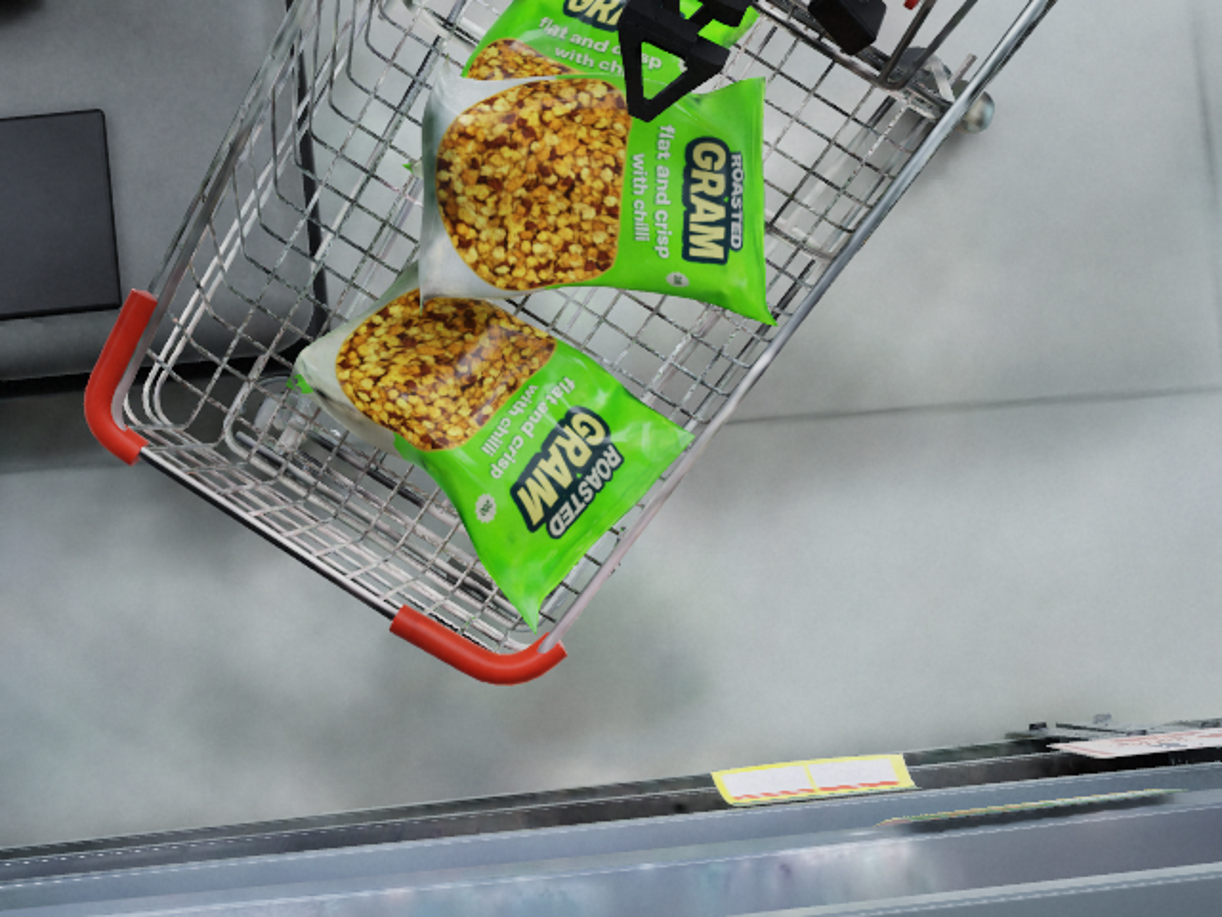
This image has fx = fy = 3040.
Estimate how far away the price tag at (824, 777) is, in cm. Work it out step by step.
True size ≈ 10.3 cm
Edge pixels: (718, 788), (906, 770)
Size in pixels = √((906 - 718)² + (788 - 770)²) = 189 px
Distance from the camera = focal length · true size / size in pixels = 3040 · 10.3 / 189 = 165.7 cm
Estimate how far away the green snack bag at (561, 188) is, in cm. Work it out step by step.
True size ≈ 22.2 cm
Edge pixels: (424, 184), (765, 195)
Size in pixels = √((765 - 424)² + (195 - 184)²) = 341 px
Distance from the camera = focal length · true size / size in pixels = 3040 · 22.2 / 341 = 197.9 cm
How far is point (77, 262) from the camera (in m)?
2.24
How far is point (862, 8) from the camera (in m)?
1.79
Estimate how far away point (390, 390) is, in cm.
191.6
